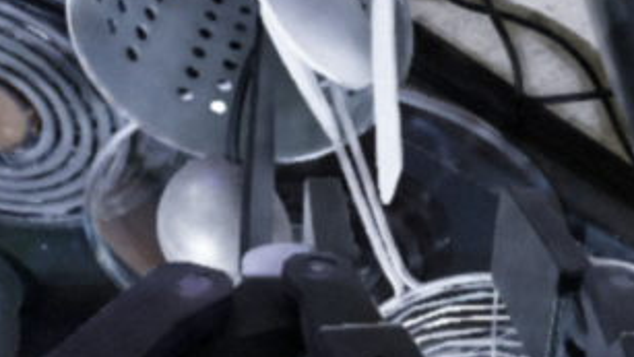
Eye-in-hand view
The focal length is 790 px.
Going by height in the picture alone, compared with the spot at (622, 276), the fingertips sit higher.
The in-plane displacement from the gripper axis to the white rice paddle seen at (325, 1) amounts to 12 mm left and 25 mm up.
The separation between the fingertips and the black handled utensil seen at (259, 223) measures 97 mm.
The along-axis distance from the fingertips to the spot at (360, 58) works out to 131 mm.
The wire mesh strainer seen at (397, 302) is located 108 mm from the end effector's fingertips.
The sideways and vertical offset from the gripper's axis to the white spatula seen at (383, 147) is 3 mm right and 10 mm down.
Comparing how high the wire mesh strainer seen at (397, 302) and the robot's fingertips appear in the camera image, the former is lower.
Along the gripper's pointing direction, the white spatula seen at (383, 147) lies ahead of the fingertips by 77 mm.
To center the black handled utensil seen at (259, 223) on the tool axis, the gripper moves 36 mm left and 38 mm down.
